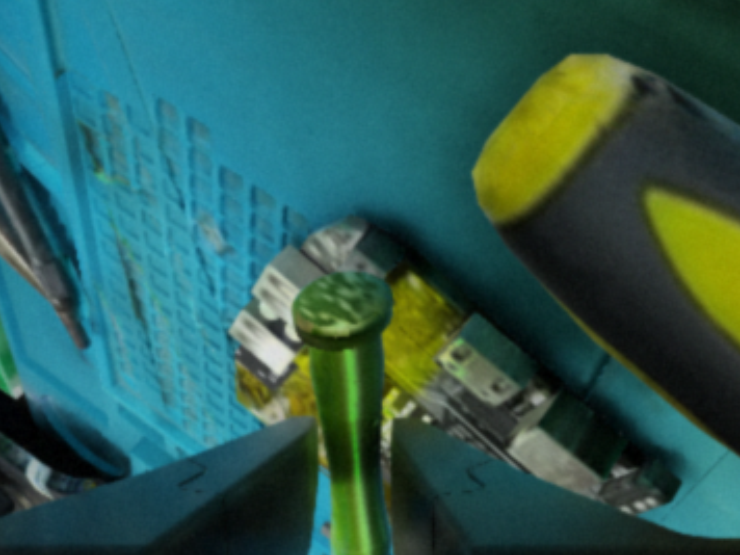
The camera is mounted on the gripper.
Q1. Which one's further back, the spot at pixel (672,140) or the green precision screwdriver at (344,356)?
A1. The green precision screwdriver at (344,356).

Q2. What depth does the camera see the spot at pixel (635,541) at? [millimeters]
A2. Approximately 81 millimeters.

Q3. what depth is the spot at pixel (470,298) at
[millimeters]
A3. Approximately 166 millimeters.

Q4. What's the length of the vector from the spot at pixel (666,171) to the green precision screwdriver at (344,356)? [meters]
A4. Approximately 0.051 meters.

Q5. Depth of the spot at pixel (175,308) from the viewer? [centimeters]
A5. Approximately 24.4 centimeters.

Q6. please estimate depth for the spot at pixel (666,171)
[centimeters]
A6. Approximately 9.6 centimeters.

